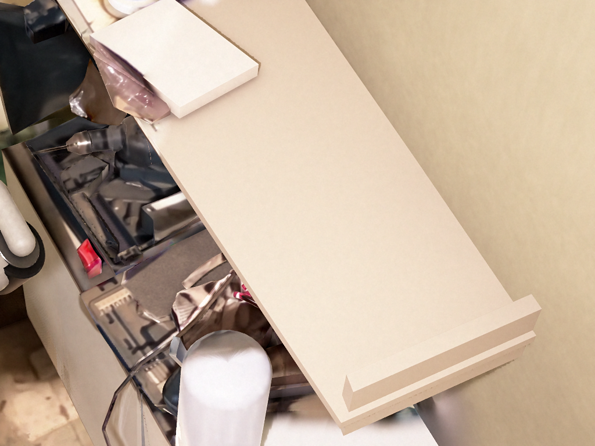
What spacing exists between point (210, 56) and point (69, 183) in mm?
501

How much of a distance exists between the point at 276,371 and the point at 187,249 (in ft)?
0.88

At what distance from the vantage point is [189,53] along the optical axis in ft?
7.12

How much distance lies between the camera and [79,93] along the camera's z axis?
2.21 m

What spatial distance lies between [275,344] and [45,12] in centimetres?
60.4

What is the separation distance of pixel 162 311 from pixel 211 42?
47.9 cm

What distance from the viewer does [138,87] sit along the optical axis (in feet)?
7.05

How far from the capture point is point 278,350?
2.40 metres

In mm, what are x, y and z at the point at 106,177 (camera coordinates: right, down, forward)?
(-314, -75, 2629)

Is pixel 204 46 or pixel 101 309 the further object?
pixel 101 309

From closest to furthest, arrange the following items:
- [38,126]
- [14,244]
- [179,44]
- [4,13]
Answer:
[14,244] → [179,44] → [4,13] → [38,126]

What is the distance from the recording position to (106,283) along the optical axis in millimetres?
2478

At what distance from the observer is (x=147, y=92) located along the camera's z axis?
2.14m

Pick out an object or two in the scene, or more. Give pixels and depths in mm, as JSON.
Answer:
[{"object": "small red block", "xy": [90, 262], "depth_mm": 2510}, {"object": "crumpled plastic bag", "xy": [105, 89], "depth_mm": 2179}, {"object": "thin bent rod", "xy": [108, 417], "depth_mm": 2434}, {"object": "flat white box", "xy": [153, 45], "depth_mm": 2170}, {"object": "white rounded cylinder", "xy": [219, 402], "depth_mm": 2134}]

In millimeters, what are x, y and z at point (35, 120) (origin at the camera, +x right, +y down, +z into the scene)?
(-421, -165, 2576)

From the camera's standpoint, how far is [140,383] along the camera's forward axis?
93.90 inches

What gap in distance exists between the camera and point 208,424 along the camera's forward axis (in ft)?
7.16

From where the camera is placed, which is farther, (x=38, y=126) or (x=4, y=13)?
(x=38, y=126)
